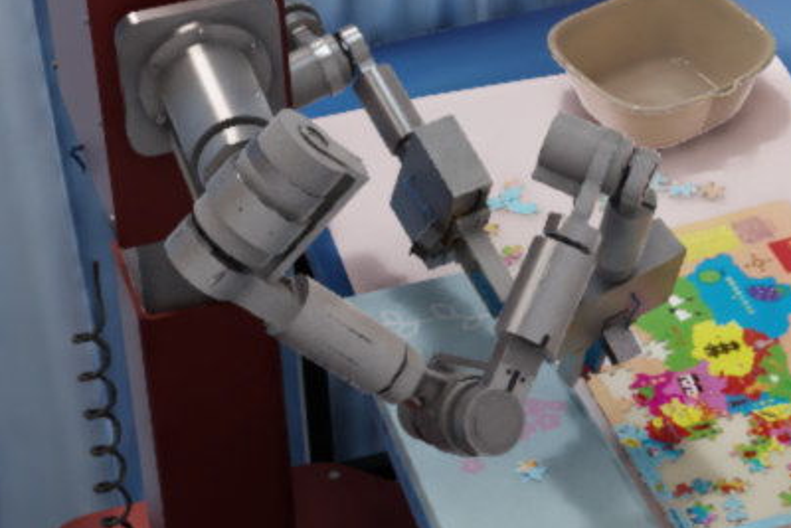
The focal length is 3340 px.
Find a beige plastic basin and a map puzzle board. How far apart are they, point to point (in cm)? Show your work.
Beige plastic basin: pixel (651, 68), depth ≈ 363.9 cm
Map puzzle board: pixel (786, 352), depth ≈ 328.7 cm
Difference in the image plane ≈ 34.8 cm
Depth difference = 363.9 - 328.7 = 35.2 cm
Straight-line distance = √(difference in the image plane² + depth difference²) = √(34.8² + 35.2²) = 49.5 cm
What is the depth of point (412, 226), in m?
3.28
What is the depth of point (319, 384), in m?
3.94
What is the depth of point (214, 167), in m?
2.80
